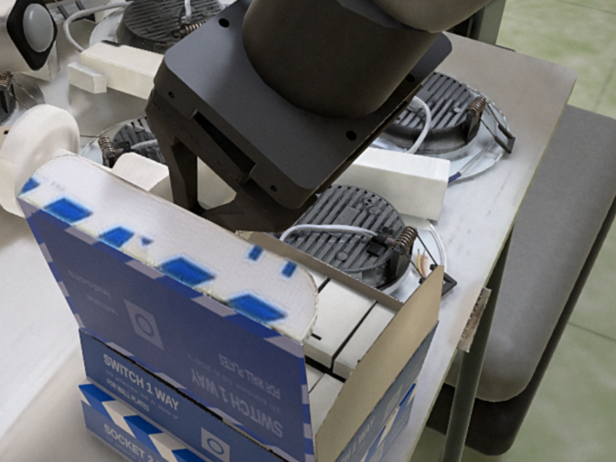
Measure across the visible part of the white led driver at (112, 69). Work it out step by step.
Actual size ≈ 2.9 cm
Endpoints: (108, 86), (120, 43)
Apparent size = √((120 − 108)² + (86 − 43)²) = 45 px
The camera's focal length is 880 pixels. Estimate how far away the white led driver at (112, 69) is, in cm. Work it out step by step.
Distance from the camera = focal length × actual size ÷ apparent size = 880 × 2.9 ÷ 45 = 56.7 cm
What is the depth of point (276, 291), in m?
0.260
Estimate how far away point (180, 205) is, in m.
0.362
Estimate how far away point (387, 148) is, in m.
0.553
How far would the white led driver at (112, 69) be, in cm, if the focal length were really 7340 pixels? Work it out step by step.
Distance from the camera = focal length × actual size ÷ apparent size = 7340 × 2.9 ÷ 45 = 473.0 cm
